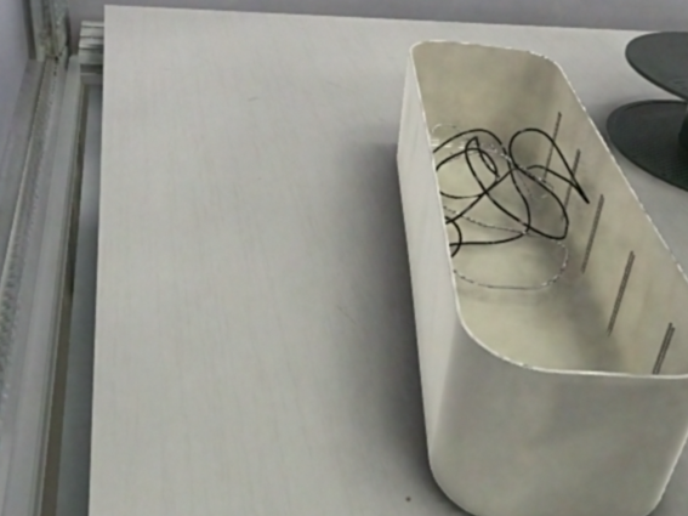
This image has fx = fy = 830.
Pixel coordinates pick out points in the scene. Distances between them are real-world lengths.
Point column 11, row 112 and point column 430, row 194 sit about 45.1 centimetres from each other.
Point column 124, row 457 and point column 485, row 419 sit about 14.4 centimetres from each other.
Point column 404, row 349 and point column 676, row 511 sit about 14.3 centimetres from each other.
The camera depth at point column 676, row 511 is 33.0 centimetres.
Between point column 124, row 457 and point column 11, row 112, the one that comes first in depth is point column 124, row 457.
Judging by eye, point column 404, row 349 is 40.5 centimetres from the camera.
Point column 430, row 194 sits 39.2 centimetres from the camera.
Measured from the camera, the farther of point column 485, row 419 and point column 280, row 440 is point column 280, row 440.
